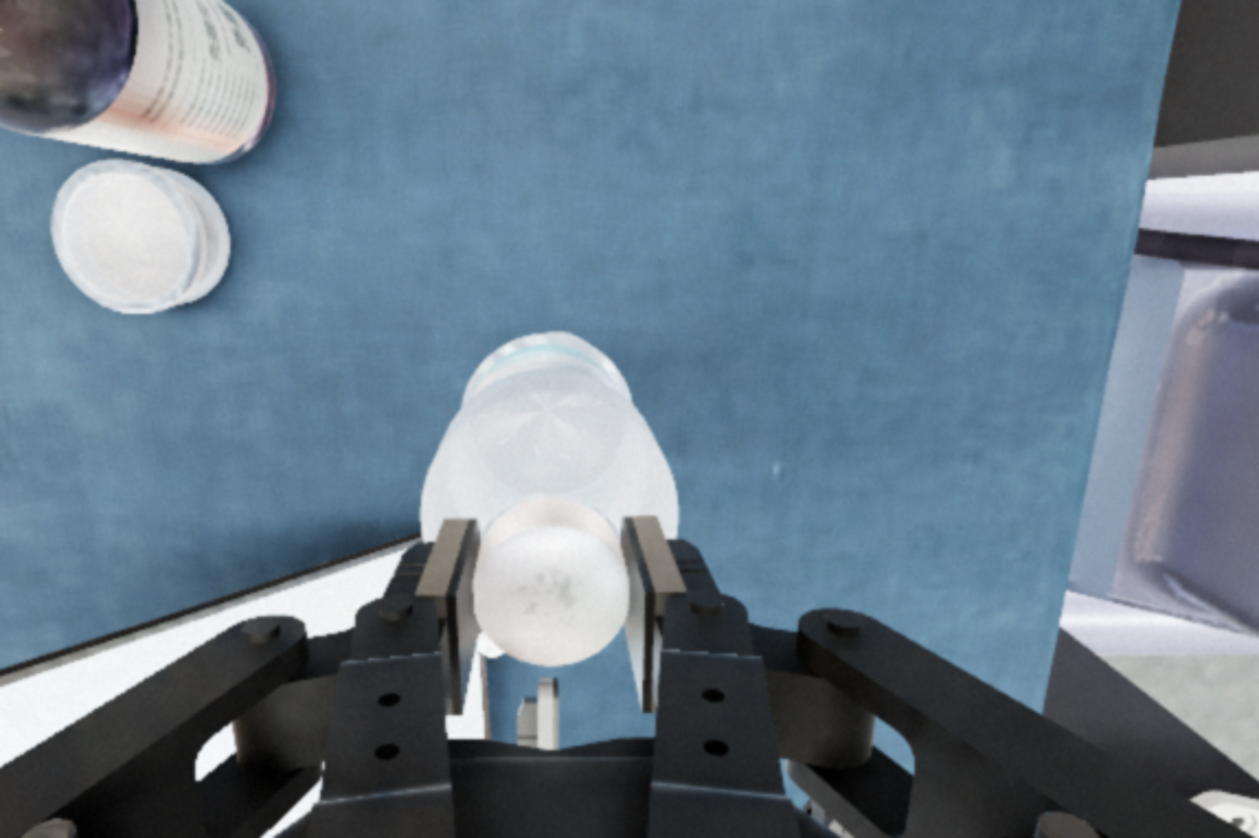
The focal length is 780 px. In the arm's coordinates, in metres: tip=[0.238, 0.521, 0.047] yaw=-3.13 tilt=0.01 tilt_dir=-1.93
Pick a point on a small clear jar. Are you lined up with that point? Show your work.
Small clear jar: pixel (218, 235)
Going straight down, the gripper lands at: (548, 408)
Offset right in the picture: about -0.145 m
Offset up in the picture: about 0.065 m
Picture right, in the arm's axes = (cos(yaw), sin(yaw)) = (cos(-3.13), sin(-3.13)) = (-1.000, -0.012)
Picture up, in the arm's axes = (-sin(yaw), cos(yaw)) = (0.012, -1.000)
Move = offset right * picture right + offset up * picture up = -0.145 * (-1.000, -0.012) + 0.065 * (0.012, -1.000) = (0.146, -0.063) m
Goal = tip + move = (0.238, 0.521) + (0.146, -0.063) = (0.384, 0.458) m
Length of the move = sqrt(0.146^2 + (-0.063)^2) = 0.159 m
Lined up (within 0.02 m)? 0.159 >= 0.02, so no
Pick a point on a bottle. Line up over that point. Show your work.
Bottle: pixel (23, 62)
Going straight down, the gripper lands at: (548, 408)
Offset right in the picture: about -0.133 m
Offset up in the picture: about 0.109 m
Picture right, in the arm's axes = (cos(yaw), sin(yaw)) = (cos(-3.13), sin(-3.13)) = (-1.000, -0.012)
Picture up, in the arm's axes = (-sin(yaw), cos(yaw)) = (0.012, -1.000)
Move = offset right * picture right + offset up * picture up = -0.133 * (-1.000, -0.012) + 0.109 * (0.012, -1.000) = (0.134, -0.107) m
Goal = tip + move = (0.238, 0.521) + (0.134, -0.107) = (0.372, 0.414) m
Length of the move = sqrt(0.134^2 + (-0.107)^2) = 0.171 m
Already lined up (within 0.02 m)? 0.171 >= 0.02, so no
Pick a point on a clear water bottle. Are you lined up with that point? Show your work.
Clear water bottle: pixel (525, 409)
Going straight down, the gripper lands at: (548, 408)
Offset right in the picture: about -0.006 m
Offset up in the picture: about 0.028 m
Picture right, in the arm's axes = (cos(yaw), sin(yaw)) = (cos(-3.13), sin(-3.13)) = (-1.000, -0.012)
Picture up, in the arm's axes = (-sin(yaw), cos(yaw)) = (0.012, -1.000)
Move = offset right * picture right + offset up * picture up = -0.006 * (-1.000, -0.012) + 0.028 * (0.012, -1.000) = (0.006, -0.028) m
Goal = tip + move = (0.238, 0.521) + (0.006, -0.028) = (0.244, 0.493) m
Length of the move = sqrt(0.006^2 + (-0.028)^2) = 0.029 m
Lined up (within 0.02 m)? 0.029 >= 0.02, so no
